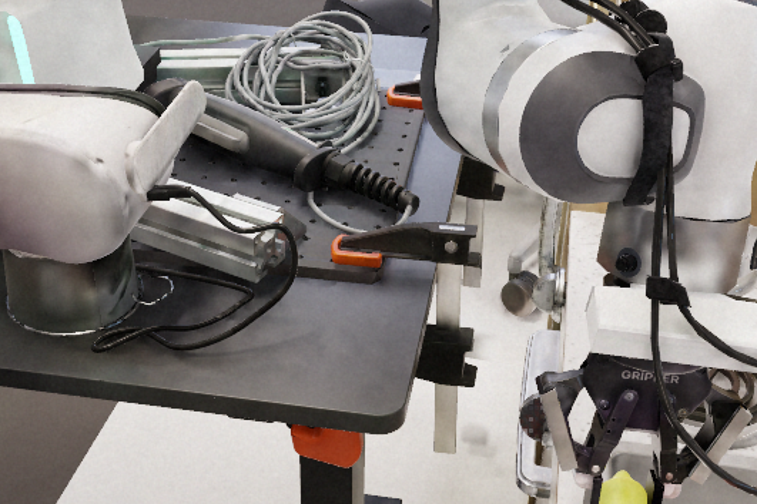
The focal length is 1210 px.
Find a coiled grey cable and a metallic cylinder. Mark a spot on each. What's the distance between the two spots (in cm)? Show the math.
Coiled grey cable: at (358, 49), depth: about 105.7 cm
Metallic cylinder: at (40, 286), depth: about 80.7 cm
Difference in the image plane: about 29.6 cm
Depth difference = 105.7 - 80.7 = 25.0 cm
Straight-line distance = sqrt(difference in the image plane^2 + depth difference^2) = sqrt(29.6^2 + 25.0^2) = 38.7 cm
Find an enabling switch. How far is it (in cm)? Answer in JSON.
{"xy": [238, 134], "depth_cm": 97.5}
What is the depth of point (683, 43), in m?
0.672
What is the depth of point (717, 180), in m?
0.704
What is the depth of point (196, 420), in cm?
180.8
